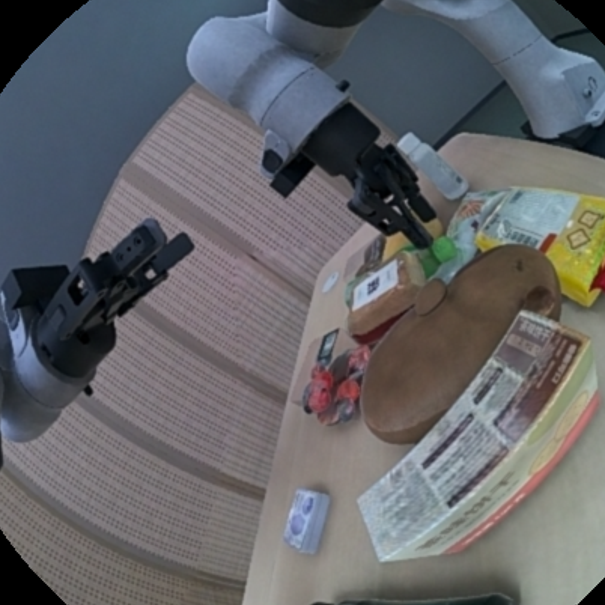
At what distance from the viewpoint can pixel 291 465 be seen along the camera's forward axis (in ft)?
1.25

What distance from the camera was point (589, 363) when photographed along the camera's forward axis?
0.232ft

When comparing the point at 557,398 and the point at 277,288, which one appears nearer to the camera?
the point at 557,398

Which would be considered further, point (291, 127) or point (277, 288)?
point (277, 288)

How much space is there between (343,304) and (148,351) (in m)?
0.93

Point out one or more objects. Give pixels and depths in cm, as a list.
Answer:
- small box [304, 515]: 24.9 cm
- bread package [398, 273]: 28.1 cm
- yellow snack bag [548, 223]: 16.6 cm
- biscuit box [516, 438]: 7.8 cm
- white bottle [456, 184]: 39.6 cm

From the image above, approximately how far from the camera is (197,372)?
3.700 ft

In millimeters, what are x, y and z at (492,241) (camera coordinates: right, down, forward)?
(202, -68, 231)

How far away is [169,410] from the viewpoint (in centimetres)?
99.6

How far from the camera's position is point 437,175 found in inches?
15.81

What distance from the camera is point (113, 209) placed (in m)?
0.95

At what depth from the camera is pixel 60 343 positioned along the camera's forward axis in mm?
156

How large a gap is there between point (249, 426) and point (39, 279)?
3.762ft

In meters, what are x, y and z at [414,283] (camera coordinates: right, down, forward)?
(0.114, -0.020, 0.257)

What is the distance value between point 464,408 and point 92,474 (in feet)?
4.00

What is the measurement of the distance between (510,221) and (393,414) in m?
0.23

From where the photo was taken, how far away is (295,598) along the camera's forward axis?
17.6cm

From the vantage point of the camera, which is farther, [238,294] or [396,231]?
[238,294]
